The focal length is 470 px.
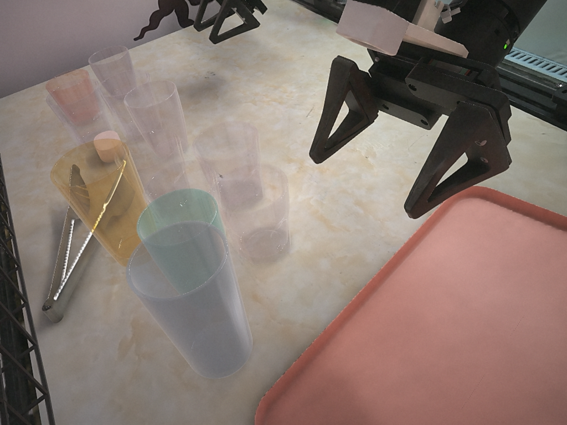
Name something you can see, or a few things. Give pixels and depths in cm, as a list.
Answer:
- blue glass [205,331]: 38.5 cm
- clear glass [254,222]: 48.4 cm

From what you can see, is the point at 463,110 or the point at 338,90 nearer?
the point at 463,110

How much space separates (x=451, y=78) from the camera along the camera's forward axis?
0.31m

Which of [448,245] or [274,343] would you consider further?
[448,245]

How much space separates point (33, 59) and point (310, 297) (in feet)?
2.98

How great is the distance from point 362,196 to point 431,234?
0.343 ft

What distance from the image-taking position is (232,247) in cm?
57.1

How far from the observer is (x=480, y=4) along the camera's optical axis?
331 mm

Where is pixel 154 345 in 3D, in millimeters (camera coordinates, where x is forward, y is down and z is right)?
(488, 137, -133)

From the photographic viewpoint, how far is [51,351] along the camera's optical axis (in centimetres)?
50.4

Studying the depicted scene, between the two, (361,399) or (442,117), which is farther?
(442,117)

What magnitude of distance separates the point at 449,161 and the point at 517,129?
412mm

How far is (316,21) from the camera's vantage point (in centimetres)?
101.2

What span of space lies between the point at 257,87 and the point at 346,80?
1.676 feet

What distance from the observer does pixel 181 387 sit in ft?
1.48

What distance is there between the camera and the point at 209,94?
0.86m

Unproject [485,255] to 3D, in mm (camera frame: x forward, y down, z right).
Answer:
(498, 46, 212)

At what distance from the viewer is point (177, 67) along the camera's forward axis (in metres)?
0.96
